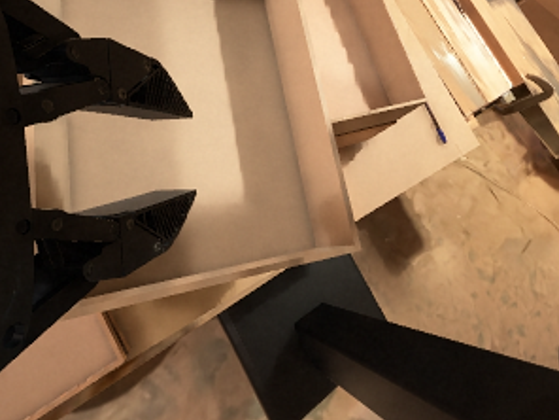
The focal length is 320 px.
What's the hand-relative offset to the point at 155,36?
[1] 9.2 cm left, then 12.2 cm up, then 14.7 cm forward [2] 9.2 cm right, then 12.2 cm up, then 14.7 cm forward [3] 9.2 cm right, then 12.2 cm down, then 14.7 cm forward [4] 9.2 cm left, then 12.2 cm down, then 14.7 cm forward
[1] 9.2 cm left, then 12.2 cm up, then 14.7 cm forward
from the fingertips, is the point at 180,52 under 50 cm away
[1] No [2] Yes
[2] Yes
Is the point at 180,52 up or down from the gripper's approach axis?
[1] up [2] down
[1] up
